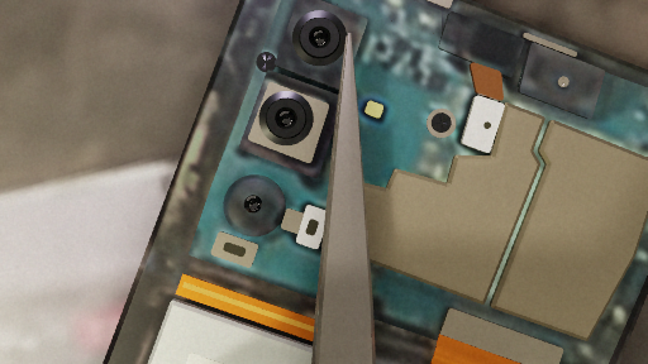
Along the camera's viewing axis, the silver tweezers at (342, 288) is 9.9 centimetres out.
From the lens, the surface at (490, 116) is about 10.8 centimetres away.
The estimated depth of the surface at (544, 233) from the camera is 10.8 centimetres.
